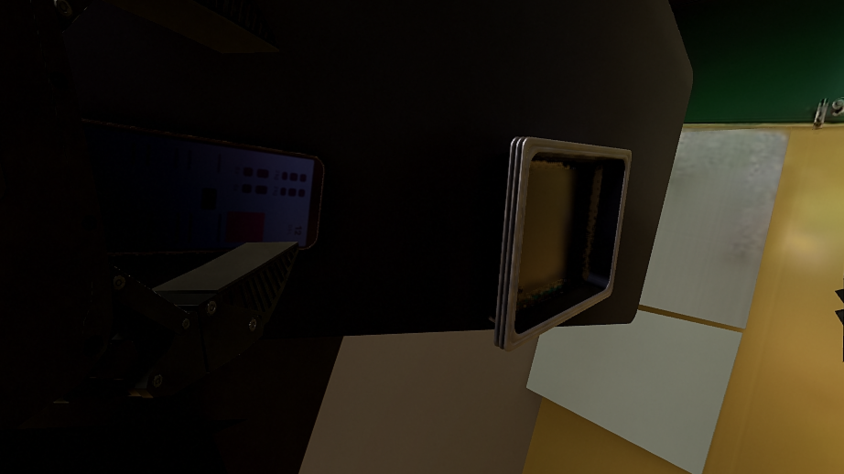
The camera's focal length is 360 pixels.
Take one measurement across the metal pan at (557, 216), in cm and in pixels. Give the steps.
Actual size ~ 25.9 cm
Opposite edges: (554, 326), (578, 142)
Apparent size = sqrt((578 - 554)**2 + (326 - 142)**2) = 186 px
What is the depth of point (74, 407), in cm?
50.1
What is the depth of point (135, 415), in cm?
55.0
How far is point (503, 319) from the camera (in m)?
0.436
